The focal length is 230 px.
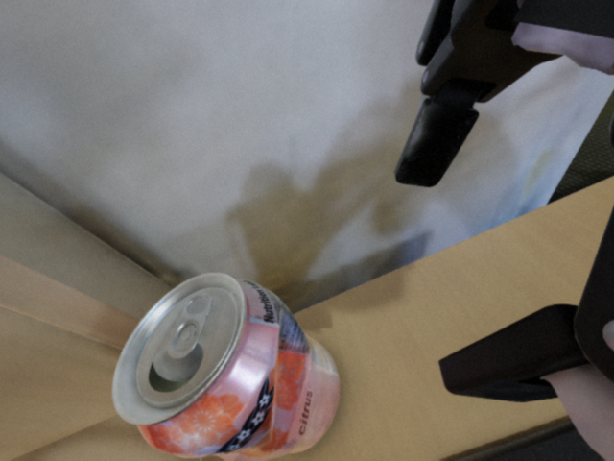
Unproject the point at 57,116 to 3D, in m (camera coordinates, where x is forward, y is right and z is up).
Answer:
(0.347, -0.354, 0.161)

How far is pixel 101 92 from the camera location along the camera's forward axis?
1.119 ft

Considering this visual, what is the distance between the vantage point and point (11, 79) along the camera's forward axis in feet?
1.029

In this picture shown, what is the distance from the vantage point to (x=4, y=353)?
0.361 feet

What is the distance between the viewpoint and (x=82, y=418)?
0.171 m

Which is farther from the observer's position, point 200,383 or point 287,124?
point 287,124

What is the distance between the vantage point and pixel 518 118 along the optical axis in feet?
1.795

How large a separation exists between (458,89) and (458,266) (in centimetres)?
15.5

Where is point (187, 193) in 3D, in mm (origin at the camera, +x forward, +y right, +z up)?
(464, -232, 72)

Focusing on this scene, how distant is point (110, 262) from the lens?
0.479m

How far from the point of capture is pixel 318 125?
0.441 m

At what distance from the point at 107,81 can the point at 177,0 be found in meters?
0.144

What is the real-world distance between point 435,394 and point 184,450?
14.3 cm

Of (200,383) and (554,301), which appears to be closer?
(200,383)

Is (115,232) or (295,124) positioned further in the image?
(115,232)

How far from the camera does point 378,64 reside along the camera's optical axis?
40.0 cm

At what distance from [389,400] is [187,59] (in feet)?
1.517

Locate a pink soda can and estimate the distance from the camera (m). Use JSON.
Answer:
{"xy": [190, 361], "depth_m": 0.092}
